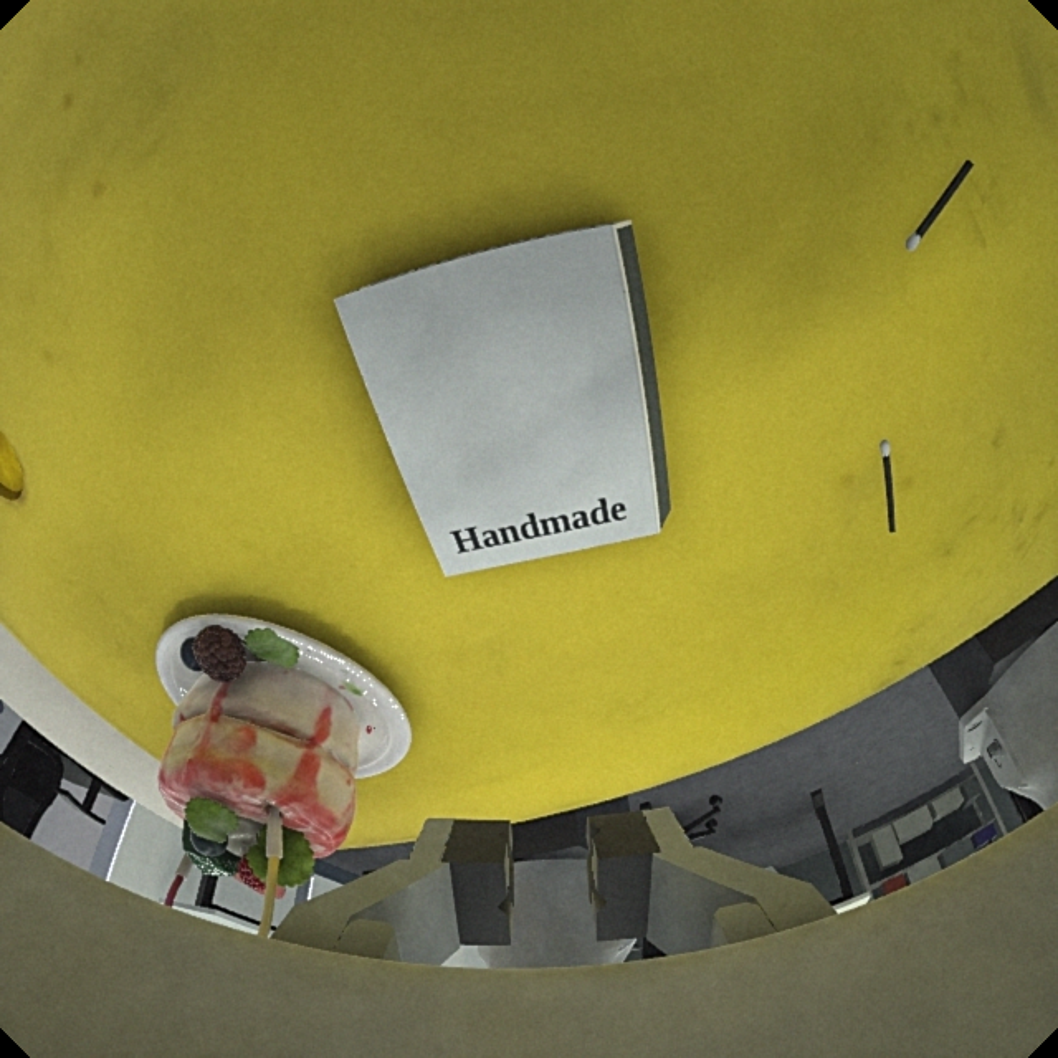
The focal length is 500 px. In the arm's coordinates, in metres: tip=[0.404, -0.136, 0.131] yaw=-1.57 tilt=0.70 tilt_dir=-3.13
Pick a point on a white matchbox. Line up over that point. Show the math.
White matchbox: at (511, 433)
Where the gripper would land: (533, 538)
Gap right in the picture: about -0.005 m
Gap up in the picture: about 0.041 m
Picture right, in the arm's axes = (cos(yaw), sin(yaw)) = (cos(-1.57), sin(-1.57)) = (0.001, -1.000)
Picture up, in the arm's axes = (-sin(yaw), cos(yaw)) = (1.000, 0.001)
Move = gap right * picture right + gap up * picture up = -0.005 * (0.001, -1.000) + 0.041 * (1.000, 0.001) = (0.041, 0.005) m
Goal = tip + move = (0.404, -0.136) + (0.041, 0.005) = (0.445, -0.131) m
Distance to move = sqrt(0.041^2 + 0.005^2) = 0.041 m
Lined up before the move (within 0.02 m)? 0.041 >= 0.02, so no
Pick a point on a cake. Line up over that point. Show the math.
Cake: at (296, 714)
Where the gripper would land: (533, 538)
Gap right in the picture: about -0.090 m
Gap up in the picture: about -0.055 m
Picture right, in the arm's axes = (cos(yaw), sin(yaw)) = (cos(-1.57), sin(-1.57)) = (0.001, -1.000)
Picture up, in the arm's axes = (-sin(yaw), cos(yaw)) = (1.000, 0.001)
Move = gap right * picture right + gap up * picture up = -0.090 * (0.001, -1.000) + (-0.055) * (1.000, 0.001) = (-0.055, 0.090) m
Goal = tip + move = (0.404, -0.136) + (-0.055, 0.090) = (0.349, -0.046) m
Distance to move = sqrt((-0.055)^2 + 0.090^2) = 0.105 m
Lined up before the move (within 0.02 m)? 0.105 >= 0.02, so no
